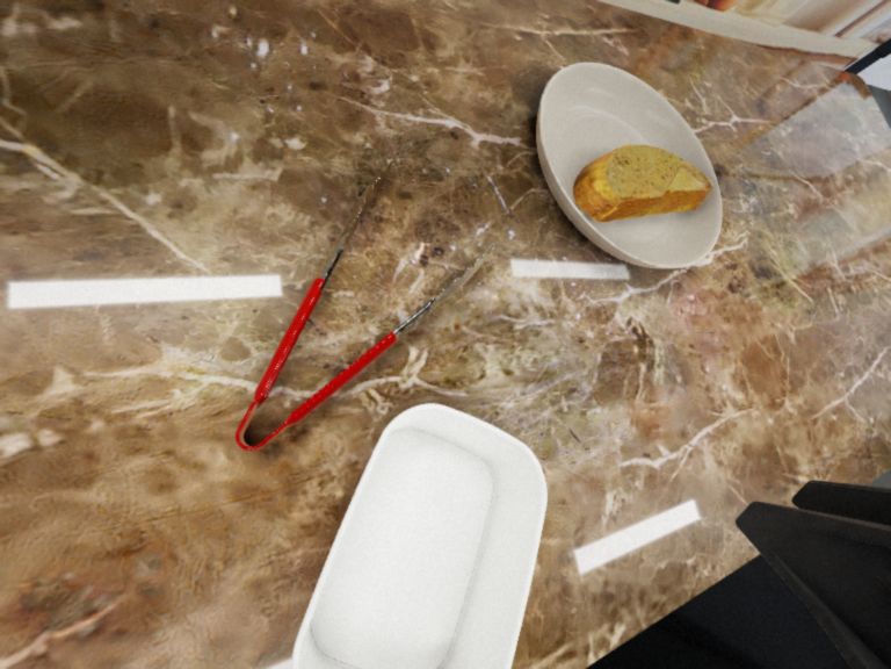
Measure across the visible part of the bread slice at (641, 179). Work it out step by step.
Actual span ~ 7.5 cm
Edge pixels: (637, 145), (646, 215)
Apparent span = sqrt((646 - 637)**2 + (215 - 145)**2) = 71 px
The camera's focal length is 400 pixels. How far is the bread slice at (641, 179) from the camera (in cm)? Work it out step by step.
Distance from the camera = focal length * actual span / apparent span = 400 * 7.5 / 71 = 42.3 cm
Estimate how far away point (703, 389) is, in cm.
42.1
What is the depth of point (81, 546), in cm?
21.0
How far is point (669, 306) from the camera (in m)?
0.437
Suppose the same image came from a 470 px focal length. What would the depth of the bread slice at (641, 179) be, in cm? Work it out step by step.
Distance from the camera = focal length * actual span / apparent span = 470 * 7.5 / 71 = 49.6 cm
